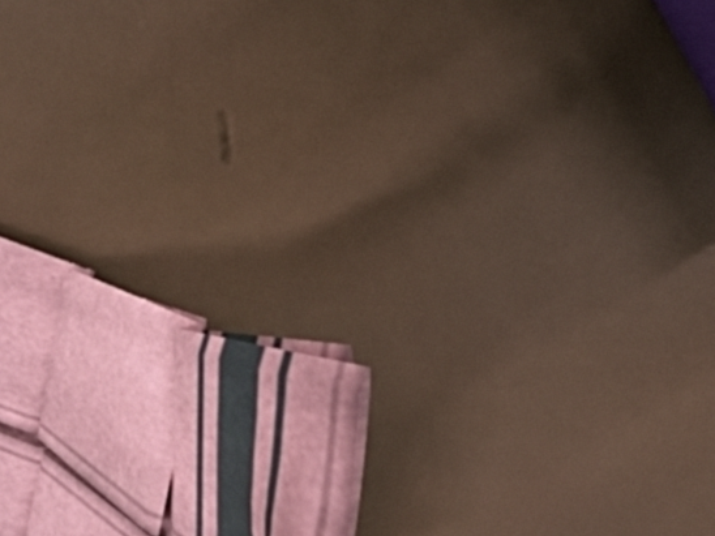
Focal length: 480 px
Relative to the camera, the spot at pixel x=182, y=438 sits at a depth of 149 millimetres.
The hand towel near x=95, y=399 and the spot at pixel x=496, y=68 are 212 millimetres apart.
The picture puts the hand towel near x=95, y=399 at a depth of 177 millimetres.
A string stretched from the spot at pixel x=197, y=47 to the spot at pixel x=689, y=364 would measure 256 millimetres.
